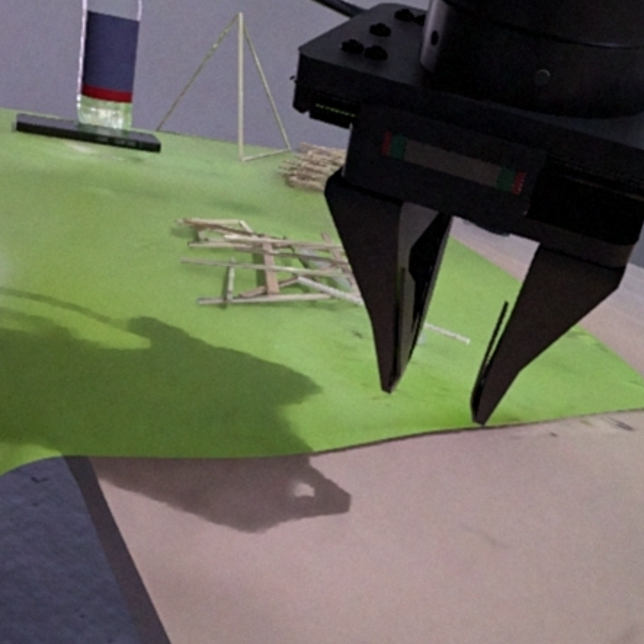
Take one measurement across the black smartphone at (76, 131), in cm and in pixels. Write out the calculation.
True size ≈ 16.1 cm
Endpoints: (16, 122), (161, 144)
Size in pixels = √((161 − 16)² + (144 − 122)²) = 147 px
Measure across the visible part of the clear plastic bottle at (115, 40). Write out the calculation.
True size ≈ 6.8 cm
Endpoints: (81, 38), (138, 42)
Size in pixels = √((138 − 81)² + (42 − 38)²) = 57 px
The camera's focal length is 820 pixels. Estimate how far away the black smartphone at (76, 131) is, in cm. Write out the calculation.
Depth = focal length × true size ÷ size in pixels = 820 × 16.1 ÷ 147 = 89.8 cm
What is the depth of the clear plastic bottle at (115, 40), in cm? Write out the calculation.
Depth = focal length × true size ÷ size in pixels = 820 × 6.8 ÷ 57 = 97.8 cm
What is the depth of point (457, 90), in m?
0.182
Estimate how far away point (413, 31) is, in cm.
21.3
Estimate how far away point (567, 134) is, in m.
0.173
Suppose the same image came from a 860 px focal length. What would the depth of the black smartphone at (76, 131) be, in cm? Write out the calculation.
Depth = focal length × true size ÷ size in pixels = 860 × 16.1 ÷ 147 = 94.2 cm
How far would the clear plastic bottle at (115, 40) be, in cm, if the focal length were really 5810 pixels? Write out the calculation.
Depth = focal length × true size ÷ size in pixels = 5810 × 6.8 ÷ 57 = 693.1 cm
